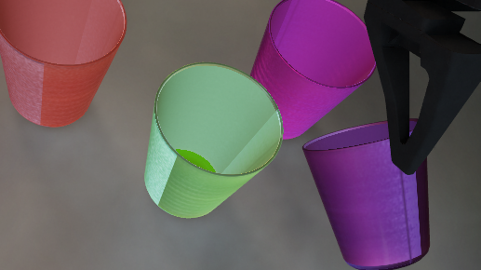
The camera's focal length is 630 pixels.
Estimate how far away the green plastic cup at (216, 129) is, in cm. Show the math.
Real size ≈ 9.2 cm
Endpoints: (205, 214), (226, 65)
Apparent size = √((226 - 205)² + (214 - 65)²) = 150 px
Distance from the camera = focal length · real size / apparent size = 630 · 9.2 / 150 = 38.6 cm
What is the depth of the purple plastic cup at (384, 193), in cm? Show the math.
Real size ≈ 6.3 cm
Endpoints: (327, 215), (427, 177)
Apparent size = √((427 - 327)² + (215 - 177)²) = 107 px
Distance from the camera = focal length · real size / apparent size = 630 · 6.3 / 107 = 37.1 cm
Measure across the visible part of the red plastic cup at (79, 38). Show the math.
Real size ≈ 7.3 cm
Endpoints: (1, 55), (126, 28)
Apparent size = √((126 - 1)² + (55 - 28)²) = 128 px
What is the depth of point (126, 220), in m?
0.401
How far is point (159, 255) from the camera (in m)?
0.395
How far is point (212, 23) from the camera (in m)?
0.497
